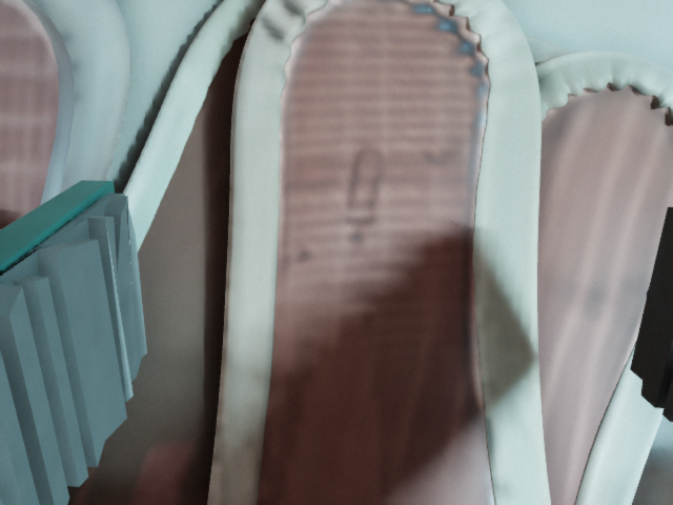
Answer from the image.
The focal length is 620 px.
How far away from the viewer does the spot at 573,431 sit? Tell me briefly.
Answer: Around 11.2 cm.
Need depth of the spot at 636,239 from the camera. Tell me briefly.
Answer: About 11.7 cm from the camera.
What's the camera depth reading for the spot at 657,425? Tell me briefly.
Answer: Depth: 11.3 cm.
Please estimate how far the spot at 217,72 lies from the spot at 573,431. Tell me briefly.
Answer: They're about 9.5 cm apart.
